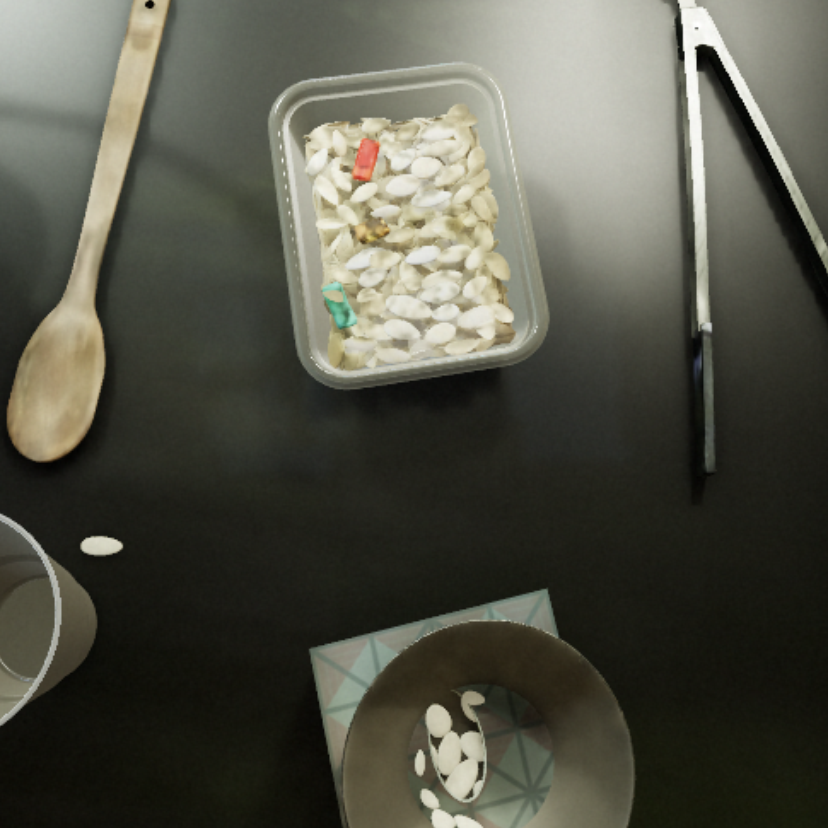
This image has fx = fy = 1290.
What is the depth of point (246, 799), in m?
0.68
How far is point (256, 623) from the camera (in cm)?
70.8
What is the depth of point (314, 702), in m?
0.70
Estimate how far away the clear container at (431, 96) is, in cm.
74.9
